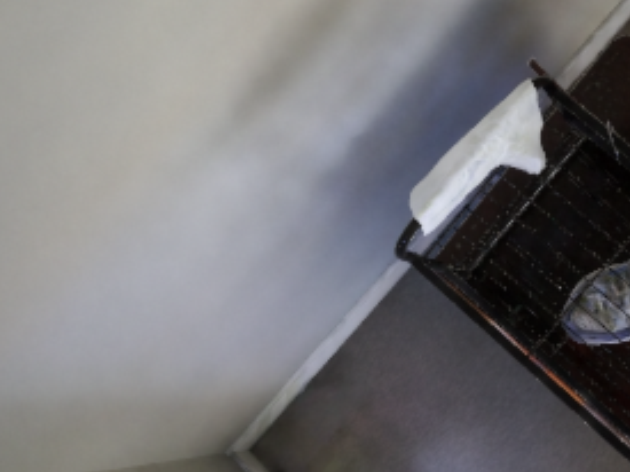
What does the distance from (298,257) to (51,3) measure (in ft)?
3.434

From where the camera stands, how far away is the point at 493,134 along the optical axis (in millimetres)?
1363

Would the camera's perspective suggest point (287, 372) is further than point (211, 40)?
Yes

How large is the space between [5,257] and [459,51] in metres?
0.922

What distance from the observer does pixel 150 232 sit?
161.9cm

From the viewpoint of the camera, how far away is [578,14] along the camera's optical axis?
2306 millimetres

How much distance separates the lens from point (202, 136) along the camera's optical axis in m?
1.533

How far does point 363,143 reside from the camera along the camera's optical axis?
6.407 feet

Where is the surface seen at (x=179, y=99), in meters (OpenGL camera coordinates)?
(-0.168, 0.170, -1.427)

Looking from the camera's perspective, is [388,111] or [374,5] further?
[388,111]

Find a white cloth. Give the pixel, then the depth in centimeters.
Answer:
(482, 152), 136.8 centimeters

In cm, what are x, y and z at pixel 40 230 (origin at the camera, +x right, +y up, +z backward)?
(-33.3, 0.7, -140.9)

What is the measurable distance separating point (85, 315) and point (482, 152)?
64.0 cm

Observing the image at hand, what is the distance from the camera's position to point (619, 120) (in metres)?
1.718

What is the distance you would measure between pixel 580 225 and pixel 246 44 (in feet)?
2.003

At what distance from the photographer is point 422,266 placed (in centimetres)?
147.1

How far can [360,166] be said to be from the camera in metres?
2.020

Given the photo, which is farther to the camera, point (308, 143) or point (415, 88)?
point (415, 88)
